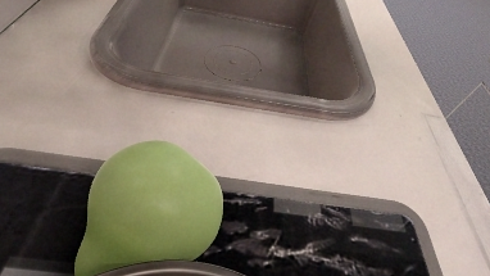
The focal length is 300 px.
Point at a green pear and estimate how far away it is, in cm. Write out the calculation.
Pixel: (153, 189)
Opposite edges: (87, 216), (221, 190)
Size in the image = sqrt((221 - 87)**2 + (216 - 190)**2) = 136 px
True size ~ 3.7 cm
Distance = focal length * true size / size in the image = 300 * 3.7 / 136 = 8.2 cm
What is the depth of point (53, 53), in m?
0.17
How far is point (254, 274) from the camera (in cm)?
10.7
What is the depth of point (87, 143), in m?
0.14
